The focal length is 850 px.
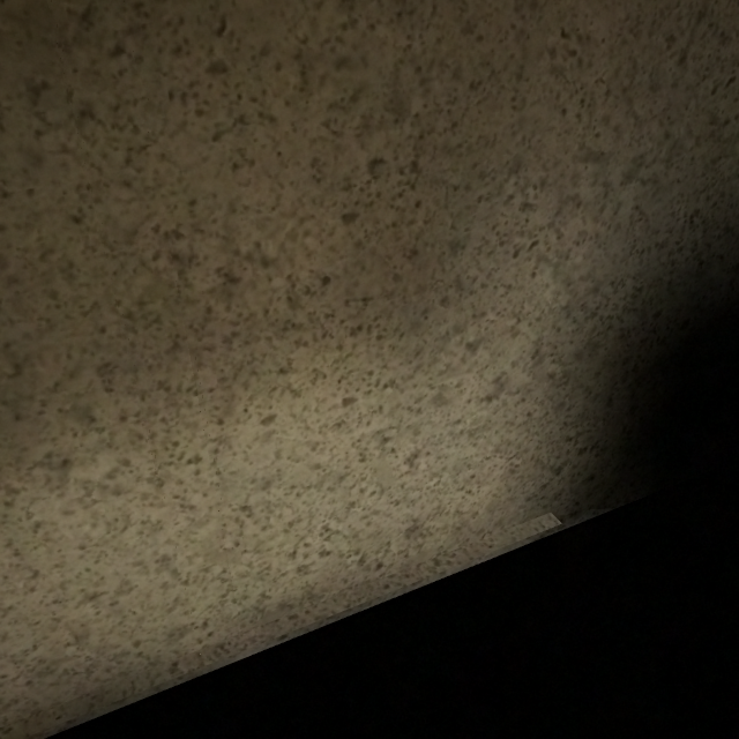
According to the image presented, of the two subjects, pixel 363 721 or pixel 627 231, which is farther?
pixel 363 721

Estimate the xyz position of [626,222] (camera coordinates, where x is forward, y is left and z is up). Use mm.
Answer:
(636, -192, 110)

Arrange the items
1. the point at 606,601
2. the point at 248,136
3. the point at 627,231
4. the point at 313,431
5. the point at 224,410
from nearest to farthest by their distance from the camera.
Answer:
the point at 248,136, the point at 224,410, the point at 313,431, the point at 627,231, the point at 606,601

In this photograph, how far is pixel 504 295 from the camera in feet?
2.021

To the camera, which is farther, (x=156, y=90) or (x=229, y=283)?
(x=229, y=283)

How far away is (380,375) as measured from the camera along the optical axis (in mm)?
601

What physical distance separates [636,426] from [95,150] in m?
0.520

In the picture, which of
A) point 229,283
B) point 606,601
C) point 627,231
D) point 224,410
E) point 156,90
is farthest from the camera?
point 606,601

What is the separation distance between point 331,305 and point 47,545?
23.9 cm

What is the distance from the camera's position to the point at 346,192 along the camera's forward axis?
0.521m

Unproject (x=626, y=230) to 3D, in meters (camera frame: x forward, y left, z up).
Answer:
(0.639, -0.193, 0.105)

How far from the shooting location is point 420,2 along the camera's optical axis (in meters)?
0.486

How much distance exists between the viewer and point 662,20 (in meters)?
0.564

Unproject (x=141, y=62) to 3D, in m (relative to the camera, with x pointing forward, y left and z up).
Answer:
(0.435, 0.117, 0.157)

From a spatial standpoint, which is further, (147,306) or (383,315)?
(383,315)

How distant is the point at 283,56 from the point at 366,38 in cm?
5.1

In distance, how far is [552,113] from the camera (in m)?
0.561

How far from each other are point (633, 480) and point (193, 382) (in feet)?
1.477

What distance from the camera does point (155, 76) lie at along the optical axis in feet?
1.448

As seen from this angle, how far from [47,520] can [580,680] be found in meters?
0.647

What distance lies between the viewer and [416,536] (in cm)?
69.6

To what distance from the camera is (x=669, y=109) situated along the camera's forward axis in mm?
603

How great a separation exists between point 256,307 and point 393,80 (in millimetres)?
159
